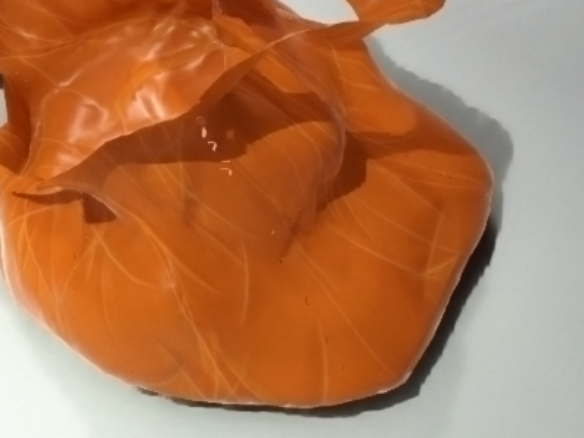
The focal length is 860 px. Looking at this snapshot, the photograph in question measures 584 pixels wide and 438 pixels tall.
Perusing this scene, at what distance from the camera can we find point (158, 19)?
0.461m

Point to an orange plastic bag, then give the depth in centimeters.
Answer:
(276, 133), 31.1 centimeters

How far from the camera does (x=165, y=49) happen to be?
1.510ft

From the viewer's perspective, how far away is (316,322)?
0.336m

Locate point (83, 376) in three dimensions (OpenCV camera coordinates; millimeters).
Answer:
(-93, 70, 372)

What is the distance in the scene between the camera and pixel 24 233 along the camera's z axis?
0.350 metres

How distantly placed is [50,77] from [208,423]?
209 millimetres

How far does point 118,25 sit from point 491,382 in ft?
0.857

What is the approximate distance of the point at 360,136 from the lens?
357mm

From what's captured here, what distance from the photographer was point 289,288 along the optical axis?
1.105ft

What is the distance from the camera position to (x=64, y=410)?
0.364m

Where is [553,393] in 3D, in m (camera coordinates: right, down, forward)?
(0.104, 0.071, 0.359)

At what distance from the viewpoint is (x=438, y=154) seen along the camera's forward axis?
0.365m
